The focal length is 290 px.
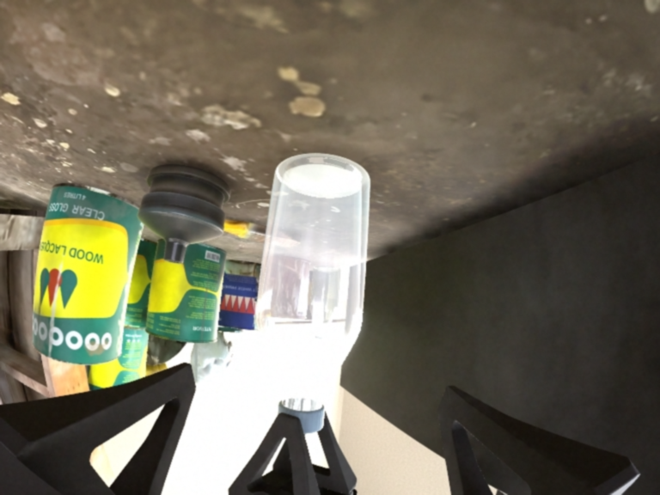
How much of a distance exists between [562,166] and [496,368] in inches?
6.08

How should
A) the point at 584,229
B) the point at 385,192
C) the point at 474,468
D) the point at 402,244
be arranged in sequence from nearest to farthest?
the point at 474,468
the point at 584,229
the point at 385,192
the point at 402,244

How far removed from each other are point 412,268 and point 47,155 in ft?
1.35

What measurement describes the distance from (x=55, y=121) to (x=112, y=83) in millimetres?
89

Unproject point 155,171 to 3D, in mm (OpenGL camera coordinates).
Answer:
(-148, 64, -209)

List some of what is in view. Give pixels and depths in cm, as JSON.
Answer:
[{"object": "clear bottle", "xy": [309, 272], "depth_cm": 15.7}, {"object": "closed green yellow can", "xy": [178, 290], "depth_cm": 51.9}]

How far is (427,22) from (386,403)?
1.157 feet

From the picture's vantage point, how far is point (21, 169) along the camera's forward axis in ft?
0.67

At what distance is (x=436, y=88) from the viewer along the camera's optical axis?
12.0cm

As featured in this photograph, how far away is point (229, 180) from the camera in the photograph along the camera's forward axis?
25.0cm

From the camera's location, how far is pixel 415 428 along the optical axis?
9.58 inches

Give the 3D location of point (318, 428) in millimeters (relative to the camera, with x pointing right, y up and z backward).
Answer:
(-7, -115, -161)

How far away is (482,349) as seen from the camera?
0.19 m

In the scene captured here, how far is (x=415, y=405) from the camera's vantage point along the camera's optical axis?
10.00 inches

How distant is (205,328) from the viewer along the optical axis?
21.53 inches

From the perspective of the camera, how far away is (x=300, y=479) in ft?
0.44

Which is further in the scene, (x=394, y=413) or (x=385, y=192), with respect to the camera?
(x=394, y=413)

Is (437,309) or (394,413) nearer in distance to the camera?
(437,309)
